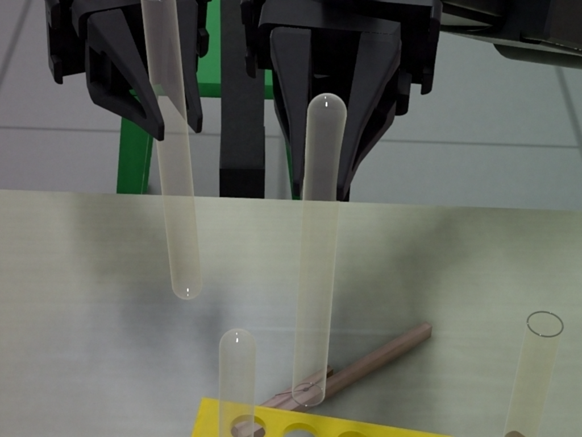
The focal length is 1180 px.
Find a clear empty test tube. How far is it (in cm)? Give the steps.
Position in the image: (311, 325)
Endpoints: (300, 248), (335, 251)
Size in pixels = √((335 − 300)² + (251 − 248)²) = 35 px
Physical size ≈ 1.9 cm
Depth = focal length × physical size / size in pixels = 1180 × 1.9 / 35 = 64.1 cm
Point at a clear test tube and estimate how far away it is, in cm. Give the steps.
Position in the image: (519, 411)
Endpoints: (516, 372), (551, 379)
Size in pixels = √((551 − 516)² + (379 − 372)²) = 36 px
Physical size ≈ 1.9 cm
Depth = focal length × physical size / size in pixels = 1180 × 1.9 / 36 = 62.3 cm
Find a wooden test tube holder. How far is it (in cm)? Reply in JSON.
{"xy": [409, 338], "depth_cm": 89.4}
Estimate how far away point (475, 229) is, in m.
1.016
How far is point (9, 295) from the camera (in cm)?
93.2
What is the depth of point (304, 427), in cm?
72.7
